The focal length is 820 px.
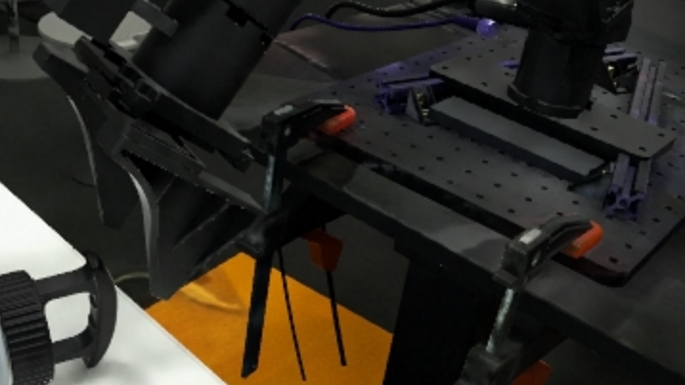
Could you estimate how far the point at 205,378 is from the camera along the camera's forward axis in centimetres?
52.7

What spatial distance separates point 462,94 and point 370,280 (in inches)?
48.29

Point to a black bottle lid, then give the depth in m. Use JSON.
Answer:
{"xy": [12, 297], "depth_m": 0.448}

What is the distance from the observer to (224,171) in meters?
2.238

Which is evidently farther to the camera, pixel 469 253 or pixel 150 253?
pixel 469 253

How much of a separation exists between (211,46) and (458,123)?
29.5 cm

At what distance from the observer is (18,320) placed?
0.442 m

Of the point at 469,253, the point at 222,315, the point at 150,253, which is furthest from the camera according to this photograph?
the point at 222,315

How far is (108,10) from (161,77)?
2.62 inches

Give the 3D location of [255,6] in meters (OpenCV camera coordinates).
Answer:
(-0.044, -0.094, 0.417)

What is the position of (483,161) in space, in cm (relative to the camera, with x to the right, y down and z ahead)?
(10.8, -2.3, 63.6)

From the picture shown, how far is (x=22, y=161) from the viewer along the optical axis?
2.134m

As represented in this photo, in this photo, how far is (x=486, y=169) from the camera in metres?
0.623

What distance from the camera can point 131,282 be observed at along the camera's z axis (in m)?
1.762

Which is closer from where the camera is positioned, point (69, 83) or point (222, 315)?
point (69, 83)

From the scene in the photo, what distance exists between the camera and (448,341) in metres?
0.684

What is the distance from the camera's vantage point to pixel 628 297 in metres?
0.522

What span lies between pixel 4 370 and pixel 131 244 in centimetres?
147.8
